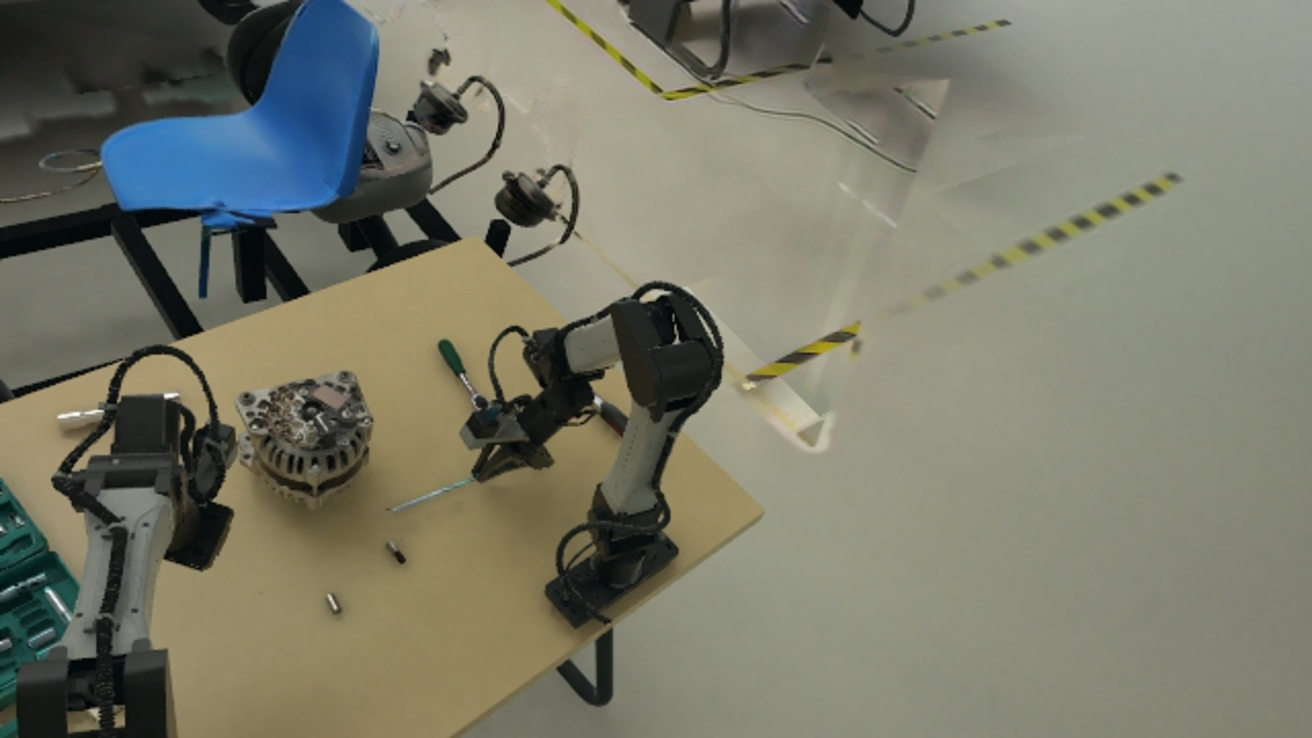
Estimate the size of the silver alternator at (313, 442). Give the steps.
Actual span ≈ 18.3 cm
Endpoints: (240, 458), (372, 430)
Apparent span = sqrt((372 - 240)^2 + (458 - 430)^2) = 135 px
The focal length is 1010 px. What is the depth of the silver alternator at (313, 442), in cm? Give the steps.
Depth = focal length * actual span / apparent span = 1010 * 18.3 / 135 = 136.9 cm
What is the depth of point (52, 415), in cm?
137.1
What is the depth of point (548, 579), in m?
1.380
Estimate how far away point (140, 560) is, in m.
0.785
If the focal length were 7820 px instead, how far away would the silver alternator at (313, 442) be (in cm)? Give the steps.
Depth = focal length * actual span / apparent span = 7820 * 18.3 / 135 = 1060.0 cm
